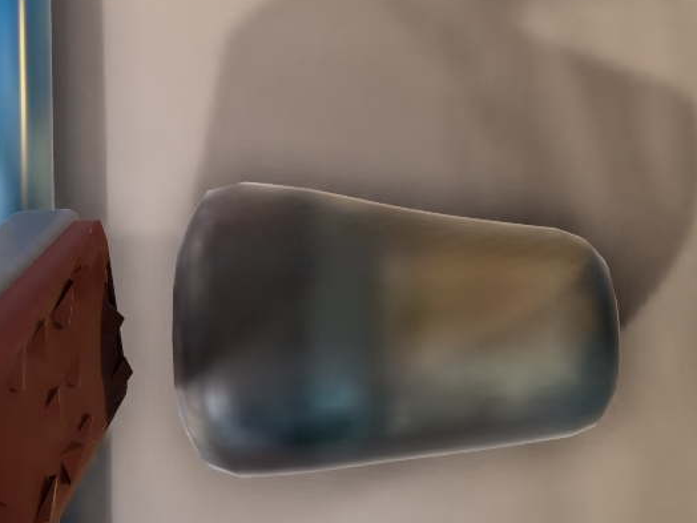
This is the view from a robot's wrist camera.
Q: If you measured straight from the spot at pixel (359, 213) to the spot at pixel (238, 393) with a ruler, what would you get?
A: That's roughly 1.8 cm.
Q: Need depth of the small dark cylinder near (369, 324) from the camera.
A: It's roughly 7.0 cm from the lens.
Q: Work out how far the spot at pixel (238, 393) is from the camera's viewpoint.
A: I'd estimate 6.9 cm.
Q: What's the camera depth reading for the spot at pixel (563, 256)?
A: It's roughly 7.4 cm from the lens.
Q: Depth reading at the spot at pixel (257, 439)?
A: It's 7.1 cm away.
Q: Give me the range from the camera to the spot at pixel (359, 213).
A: 7.4 cm from the camera.
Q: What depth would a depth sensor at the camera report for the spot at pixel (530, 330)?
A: Roughly 7.2 cm from the viewpoint.
